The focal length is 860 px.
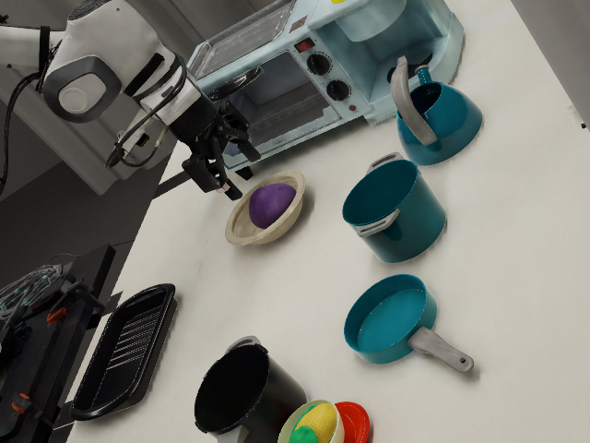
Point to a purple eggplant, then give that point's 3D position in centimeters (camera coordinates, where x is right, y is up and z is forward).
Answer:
(267, 197), at (-4.1, 3.6, 131.5)

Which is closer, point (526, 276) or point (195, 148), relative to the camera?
point (526, 276)

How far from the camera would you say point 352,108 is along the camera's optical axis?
1378 millimetres

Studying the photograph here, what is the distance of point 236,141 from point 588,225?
0.578 meters

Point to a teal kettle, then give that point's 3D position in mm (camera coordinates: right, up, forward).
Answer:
[431,125], at (187, 132, 1180)

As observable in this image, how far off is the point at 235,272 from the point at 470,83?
0.463m

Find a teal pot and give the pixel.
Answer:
[389,227]

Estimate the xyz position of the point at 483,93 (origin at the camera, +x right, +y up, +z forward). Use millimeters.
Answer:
(276, 187, 1263)

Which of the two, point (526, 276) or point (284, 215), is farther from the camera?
point (284, 215)

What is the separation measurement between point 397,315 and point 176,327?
0.442 meters

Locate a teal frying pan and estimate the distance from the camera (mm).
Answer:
(378,314), 1055 mm

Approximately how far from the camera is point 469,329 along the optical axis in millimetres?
942

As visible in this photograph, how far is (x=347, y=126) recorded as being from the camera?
4.786ft

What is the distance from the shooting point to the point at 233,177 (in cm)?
160.0

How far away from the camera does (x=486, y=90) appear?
4.146ft

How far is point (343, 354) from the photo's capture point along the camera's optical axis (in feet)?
3.432

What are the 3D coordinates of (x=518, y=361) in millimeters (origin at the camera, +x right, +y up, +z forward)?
(225, -141, 868)

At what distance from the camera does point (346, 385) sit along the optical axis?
1.004 m

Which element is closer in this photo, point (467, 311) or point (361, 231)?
point (467, 311)

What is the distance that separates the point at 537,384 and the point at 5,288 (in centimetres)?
124.2

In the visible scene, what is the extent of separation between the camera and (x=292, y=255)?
1.279 meters

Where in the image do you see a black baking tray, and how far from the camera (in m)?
(103, 389), 1.347 m
